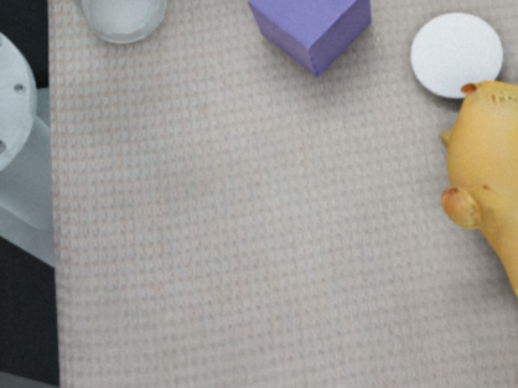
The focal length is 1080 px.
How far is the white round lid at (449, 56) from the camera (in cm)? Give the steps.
True size ≈ 7.7 cm
Endpoints: (416, 76), (495, 31)
Apparent size = √((495 − 416)² + (76 − 31)²) = 91 px
Distance from the camera = focal length × true size ÷ apparent size = 1080 × 7.7 ÷ 91 = 91.4 cm
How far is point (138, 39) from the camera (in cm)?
95.5
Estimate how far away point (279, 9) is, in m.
0.873
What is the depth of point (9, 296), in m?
1.129
